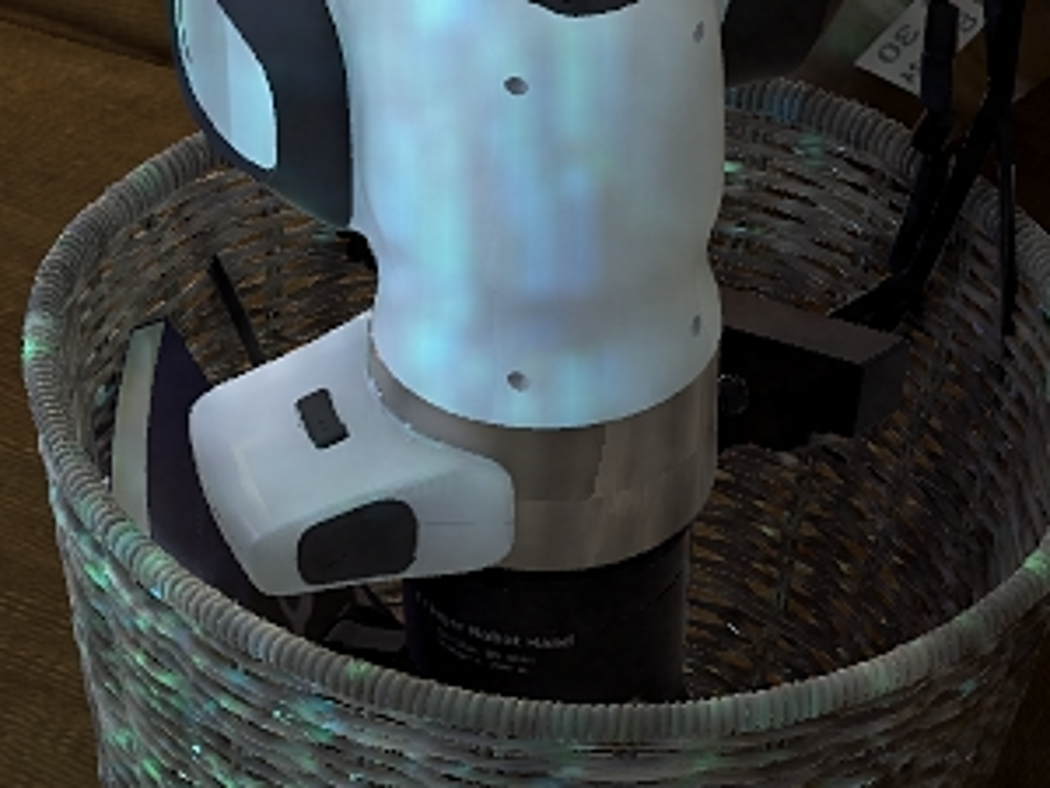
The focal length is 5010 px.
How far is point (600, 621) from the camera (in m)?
1.275
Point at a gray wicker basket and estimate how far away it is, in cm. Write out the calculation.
Position in the image: (176, 656)
Opposite edges: (84, 682), (1007, 736)
Span in the image = √((1007 − 84)² + (736 − 682)²) = 925 px
Actual span ≈ 23.4 cm
Distance from the camera = focal length × actual span ÷ span in the image = 5010 × 23.4 ÷ 925 = 126.7 cm
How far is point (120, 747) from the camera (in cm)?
129.9
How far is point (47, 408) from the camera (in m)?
1.250
